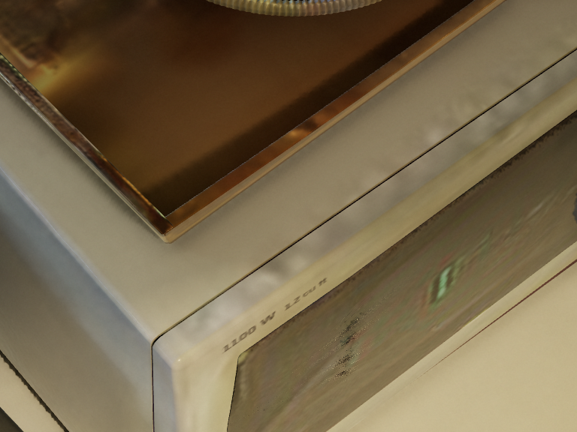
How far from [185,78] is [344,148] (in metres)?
0.108

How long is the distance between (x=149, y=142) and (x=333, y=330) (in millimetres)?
167

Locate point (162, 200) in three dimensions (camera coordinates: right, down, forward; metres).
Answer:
(-0.075, -0.009, 1.363)

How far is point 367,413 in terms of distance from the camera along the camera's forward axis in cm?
160.3

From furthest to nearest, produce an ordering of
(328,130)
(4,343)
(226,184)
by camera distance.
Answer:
(4,343), (328,130), (226,184)

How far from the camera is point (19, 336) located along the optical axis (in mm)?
1561

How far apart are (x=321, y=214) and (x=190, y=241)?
0.081 m

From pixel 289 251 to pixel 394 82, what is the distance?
0.462 feet

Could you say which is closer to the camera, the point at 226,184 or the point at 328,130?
the point at 226,184

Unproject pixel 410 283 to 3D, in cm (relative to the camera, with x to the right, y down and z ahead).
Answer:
(7.8, 4.3, 145.7)

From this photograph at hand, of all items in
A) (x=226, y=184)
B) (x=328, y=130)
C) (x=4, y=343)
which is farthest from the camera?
(x=4, y=343)

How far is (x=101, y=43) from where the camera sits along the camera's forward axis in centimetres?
142.1

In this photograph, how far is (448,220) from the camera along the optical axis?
1.432 m

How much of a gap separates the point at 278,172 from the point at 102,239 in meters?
0.116

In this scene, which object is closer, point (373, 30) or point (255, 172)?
point (255, 172)

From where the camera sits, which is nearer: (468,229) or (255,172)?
(255,172)

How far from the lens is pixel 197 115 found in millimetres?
1396

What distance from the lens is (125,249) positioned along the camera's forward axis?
53.24 inches

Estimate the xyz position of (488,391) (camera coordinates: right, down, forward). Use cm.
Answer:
(14.5, 12.8, 165.4)

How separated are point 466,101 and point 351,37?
0.274 feet

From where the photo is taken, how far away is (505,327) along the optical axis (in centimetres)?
168.2

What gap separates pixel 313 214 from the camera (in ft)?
4.493

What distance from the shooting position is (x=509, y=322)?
1.685m
